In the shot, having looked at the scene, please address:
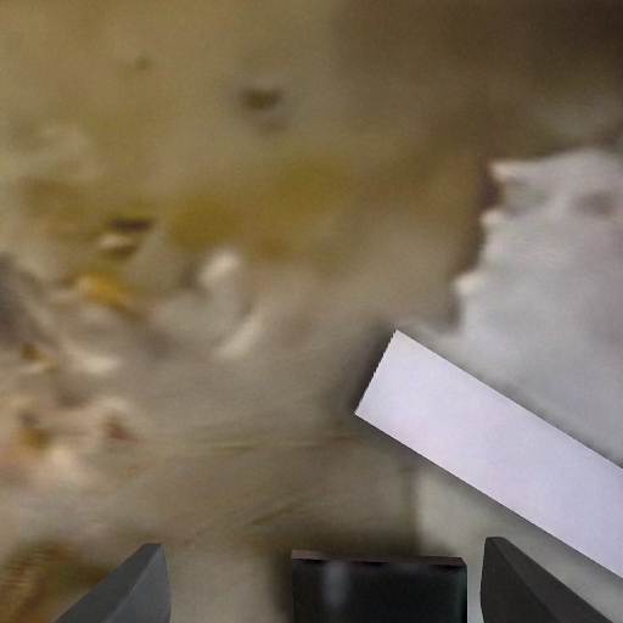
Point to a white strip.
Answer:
(487,439)

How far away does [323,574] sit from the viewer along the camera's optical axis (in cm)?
11.5

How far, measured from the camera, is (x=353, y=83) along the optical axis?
127 millimetres

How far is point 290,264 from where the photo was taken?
125mm

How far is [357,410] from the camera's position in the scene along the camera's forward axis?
0.390ft

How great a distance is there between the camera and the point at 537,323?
0.405ft

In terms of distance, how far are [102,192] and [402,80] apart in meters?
0.065

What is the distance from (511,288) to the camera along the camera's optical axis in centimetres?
12.4

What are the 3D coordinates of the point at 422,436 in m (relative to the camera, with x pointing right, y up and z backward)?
(0.021, -0.024, -0.118)

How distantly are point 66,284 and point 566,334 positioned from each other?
0.100 metres

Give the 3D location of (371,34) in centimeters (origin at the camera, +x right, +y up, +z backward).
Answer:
(1.2, 5.7, -12.8)

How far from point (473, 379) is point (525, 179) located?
0.042 meters

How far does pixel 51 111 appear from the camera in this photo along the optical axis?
0.420 ft

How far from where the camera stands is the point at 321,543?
0.121m

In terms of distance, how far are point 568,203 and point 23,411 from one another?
0.382 ft
